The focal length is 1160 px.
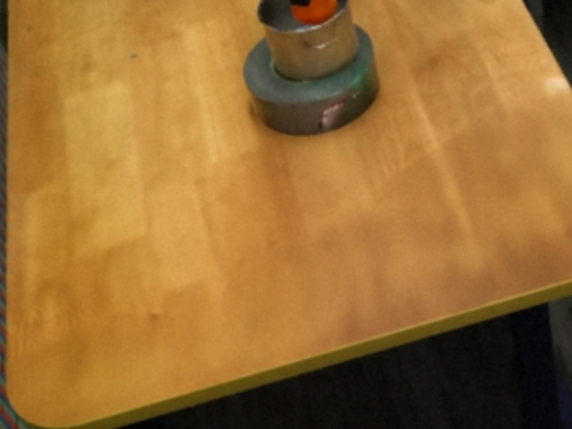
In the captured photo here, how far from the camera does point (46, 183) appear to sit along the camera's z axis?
126.3 cm

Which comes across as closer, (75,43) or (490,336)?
(75,43)

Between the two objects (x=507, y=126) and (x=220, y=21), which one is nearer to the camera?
(x=507, y=126)

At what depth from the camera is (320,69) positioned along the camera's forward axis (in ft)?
3.91

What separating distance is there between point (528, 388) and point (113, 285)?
449mm

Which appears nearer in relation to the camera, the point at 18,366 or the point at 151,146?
the point at 18,366

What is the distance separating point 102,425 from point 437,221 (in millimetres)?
357

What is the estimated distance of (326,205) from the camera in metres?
1.14

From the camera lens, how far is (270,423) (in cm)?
188.1

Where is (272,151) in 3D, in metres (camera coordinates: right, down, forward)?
(-0.014, -0.065, 1.215)

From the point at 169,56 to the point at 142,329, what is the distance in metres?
0.41

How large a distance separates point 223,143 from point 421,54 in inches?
9.39

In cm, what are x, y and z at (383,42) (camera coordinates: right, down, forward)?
(10.9, -19.3, 129.9)

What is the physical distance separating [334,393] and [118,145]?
2.493ft

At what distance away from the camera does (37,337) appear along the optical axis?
1109 millimetres

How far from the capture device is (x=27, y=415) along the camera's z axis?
1046 millimetres

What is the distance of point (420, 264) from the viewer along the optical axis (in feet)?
3.48

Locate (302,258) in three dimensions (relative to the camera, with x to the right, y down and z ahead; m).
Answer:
(0.016, 0.041, 1.100)

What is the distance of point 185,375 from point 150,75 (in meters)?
0.45

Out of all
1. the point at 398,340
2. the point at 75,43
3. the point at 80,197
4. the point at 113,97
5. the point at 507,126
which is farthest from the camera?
the point at 75,43

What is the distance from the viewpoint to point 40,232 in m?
1.21

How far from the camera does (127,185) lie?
4.038 ft

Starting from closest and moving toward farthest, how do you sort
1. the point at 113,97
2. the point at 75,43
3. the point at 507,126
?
the point at 507,126, the point at 113,97, the point at 75,43
